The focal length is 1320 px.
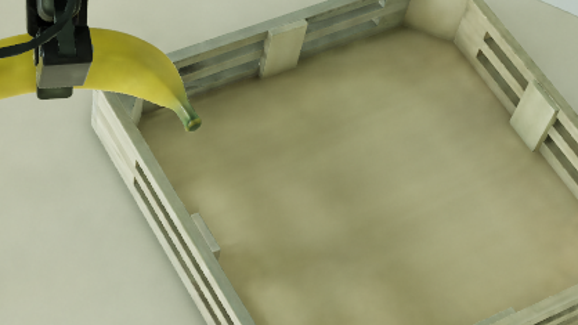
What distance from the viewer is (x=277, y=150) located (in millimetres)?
934

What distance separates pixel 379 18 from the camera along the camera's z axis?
100.0 centimetres

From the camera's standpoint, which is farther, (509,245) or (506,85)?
(506,85)

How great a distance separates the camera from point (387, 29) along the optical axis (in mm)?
1019

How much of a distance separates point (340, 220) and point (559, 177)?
17.2 cm

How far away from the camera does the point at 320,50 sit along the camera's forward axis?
3.248 feet

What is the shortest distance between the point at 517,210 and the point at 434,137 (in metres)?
0.081

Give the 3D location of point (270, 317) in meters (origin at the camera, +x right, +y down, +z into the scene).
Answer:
(-0.012, 0.100, 0.854)

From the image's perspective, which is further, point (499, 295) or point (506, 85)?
point (506, 85)

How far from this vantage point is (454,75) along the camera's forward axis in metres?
1.003

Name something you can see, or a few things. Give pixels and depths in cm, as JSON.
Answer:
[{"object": "wooden crate", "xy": [378, 251], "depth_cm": 89.9}]

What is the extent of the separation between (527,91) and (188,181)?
0.253 metres

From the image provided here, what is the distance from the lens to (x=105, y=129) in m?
0.896

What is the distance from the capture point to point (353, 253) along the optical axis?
0.894 meters

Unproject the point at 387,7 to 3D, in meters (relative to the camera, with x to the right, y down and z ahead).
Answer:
(0.074, -0.117, 0.993)

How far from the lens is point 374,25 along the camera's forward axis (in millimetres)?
1006

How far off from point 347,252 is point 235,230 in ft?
0.254
